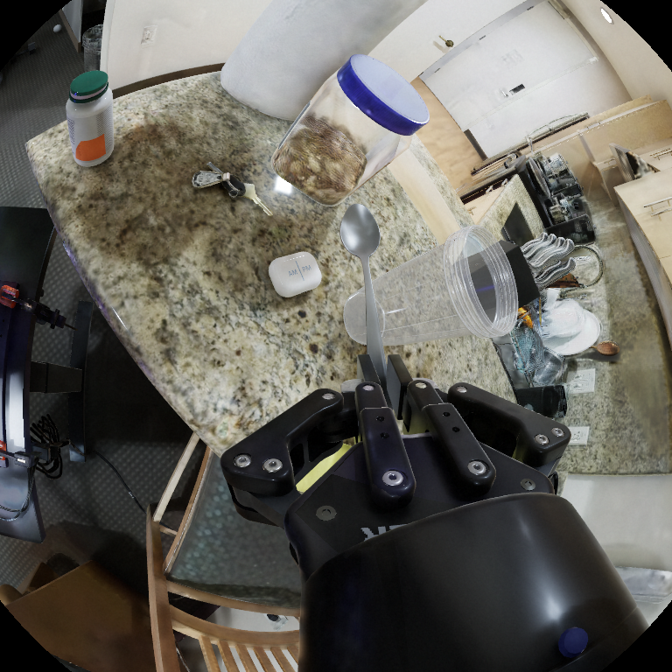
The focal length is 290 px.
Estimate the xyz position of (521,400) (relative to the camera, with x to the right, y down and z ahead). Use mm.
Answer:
(474, 165, 641)

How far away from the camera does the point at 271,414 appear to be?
0.970 ft

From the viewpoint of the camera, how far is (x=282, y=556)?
0.565m

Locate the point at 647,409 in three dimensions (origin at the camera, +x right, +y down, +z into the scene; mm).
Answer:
(918, 216, 499)

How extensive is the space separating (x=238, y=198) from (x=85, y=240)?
181mm

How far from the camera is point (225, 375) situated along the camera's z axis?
0.904 feet

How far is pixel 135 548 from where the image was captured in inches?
31.33

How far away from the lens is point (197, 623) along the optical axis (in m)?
0.363

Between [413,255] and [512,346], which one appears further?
[512,346]

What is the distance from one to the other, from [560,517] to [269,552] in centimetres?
72.9

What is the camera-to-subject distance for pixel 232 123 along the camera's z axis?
0.313m

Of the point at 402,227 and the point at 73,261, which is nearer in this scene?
the point at 73,261

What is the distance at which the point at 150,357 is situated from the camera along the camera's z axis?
238 mm

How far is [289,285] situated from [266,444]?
0.234 meters

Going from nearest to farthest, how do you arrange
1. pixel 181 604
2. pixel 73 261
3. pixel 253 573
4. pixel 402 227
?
pixel 73 261, pixel 402 227, pixel 253 573, pixel 181 604

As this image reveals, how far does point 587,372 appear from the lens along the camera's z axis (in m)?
0.785

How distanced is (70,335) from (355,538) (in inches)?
50.90
